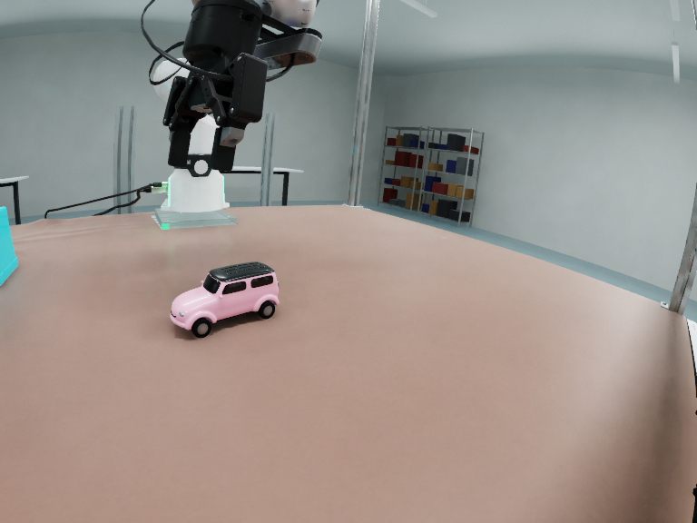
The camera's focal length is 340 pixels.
The additional distance from the camera to the point at (283, 52), beyond the point at (93, 451), is 16.0 cm.
In the comparison between the point at (460, 459) and the point at (136, 455), the closer to the camera is the point at (136, 455).
From where the picture was taken, the point at (225, 512) is about 13.9 cm away.
